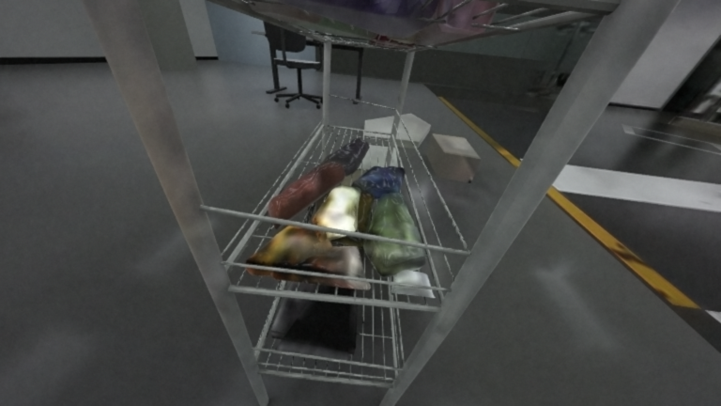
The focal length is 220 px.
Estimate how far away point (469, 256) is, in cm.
19.9
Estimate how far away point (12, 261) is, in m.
0.674
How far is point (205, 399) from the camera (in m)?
0.458
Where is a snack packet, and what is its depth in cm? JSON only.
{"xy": [312, 192], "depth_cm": 35.3}
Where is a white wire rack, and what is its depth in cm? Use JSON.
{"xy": [576, 117], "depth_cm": 12.0}
